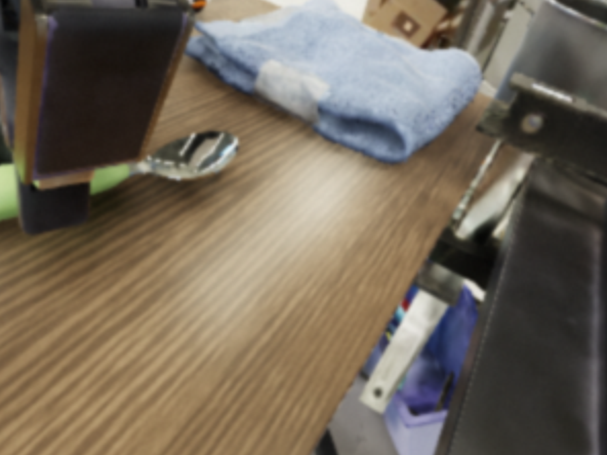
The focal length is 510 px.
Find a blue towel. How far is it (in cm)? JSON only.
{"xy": [378, 119], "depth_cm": 27.4}
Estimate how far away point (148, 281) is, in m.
0.184
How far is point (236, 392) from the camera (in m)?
0.157
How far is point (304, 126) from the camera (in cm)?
30.4
